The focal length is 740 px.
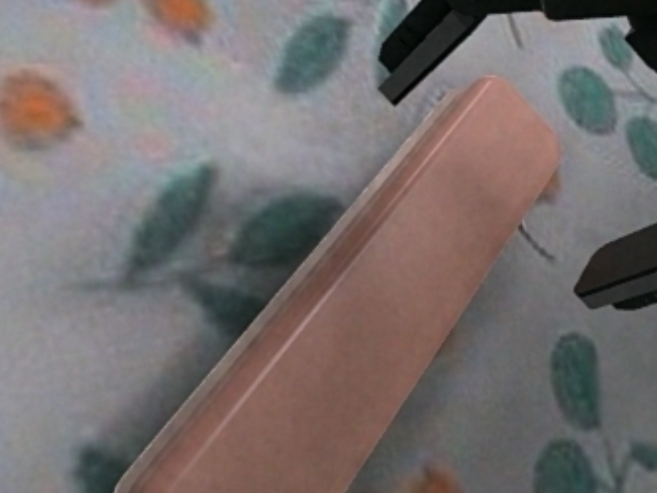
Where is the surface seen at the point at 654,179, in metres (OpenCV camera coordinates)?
(0.144, -0.030, 0.322)

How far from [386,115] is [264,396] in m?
0.123

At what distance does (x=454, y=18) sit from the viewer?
16.9cm

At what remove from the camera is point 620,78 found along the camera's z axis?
333 millimetres

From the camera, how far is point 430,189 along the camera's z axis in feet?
0.755

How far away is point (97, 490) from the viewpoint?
0.185 meters

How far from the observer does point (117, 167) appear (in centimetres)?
21.6

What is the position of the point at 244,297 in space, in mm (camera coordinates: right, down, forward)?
(-25, 16, 219)

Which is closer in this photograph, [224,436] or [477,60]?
[224,436]

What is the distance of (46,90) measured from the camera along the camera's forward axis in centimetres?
21.4

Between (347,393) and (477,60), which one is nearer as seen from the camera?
(347,393)

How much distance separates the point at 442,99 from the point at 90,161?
125 mm

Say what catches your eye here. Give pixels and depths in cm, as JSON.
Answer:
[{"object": "pink bar", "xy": [307, 402], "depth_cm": 18.9}]

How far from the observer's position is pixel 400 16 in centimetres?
28.4

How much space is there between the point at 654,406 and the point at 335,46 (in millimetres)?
183

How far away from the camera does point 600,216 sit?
0.981ft
